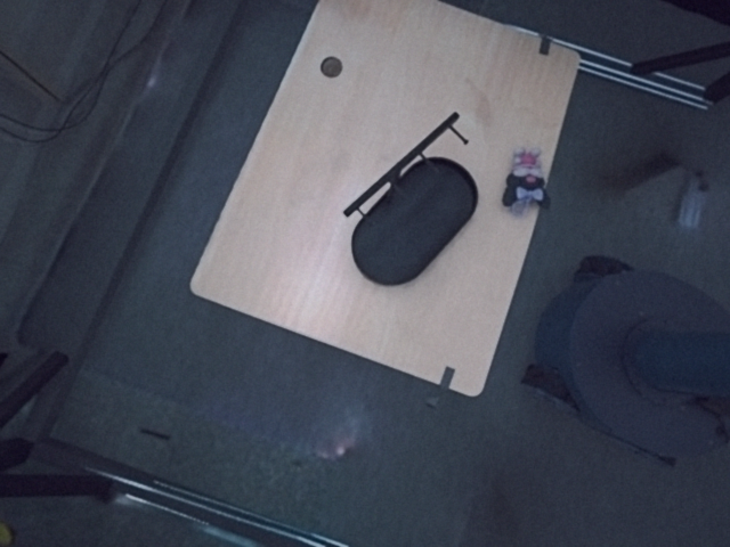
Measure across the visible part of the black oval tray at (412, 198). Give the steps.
Actual size: about 30.2 cm
Opposite edges: (354, 265), (464, 168)
Size in the image = sqrt((464 - 354)^2 + (265 - 168)^2) = 147 px
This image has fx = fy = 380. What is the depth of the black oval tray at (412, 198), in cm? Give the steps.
Depth = focal length * actual size / size in the image = 380 * 30.2 / 147 = 78.1 cm
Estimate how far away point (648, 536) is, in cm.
131.1
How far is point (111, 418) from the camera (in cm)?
127.3
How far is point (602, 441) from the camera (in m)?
1.353
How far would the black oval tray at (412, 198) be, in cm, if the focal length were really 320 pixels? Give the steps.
Depth = focal length * actual size / size in the image = 320 * 30.2 / 147 = 65.7 cm
